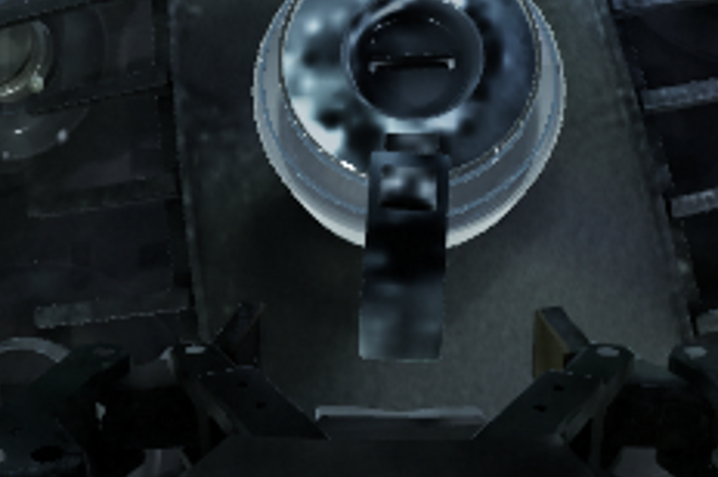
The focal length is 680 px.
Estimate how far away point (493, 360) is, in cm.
30.2
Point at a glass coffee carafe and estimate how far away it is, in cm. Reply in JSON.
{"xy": [357, 122], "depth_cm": 23.1}
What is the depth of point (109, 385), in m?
0.126
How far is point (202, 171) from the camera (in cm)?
32.6
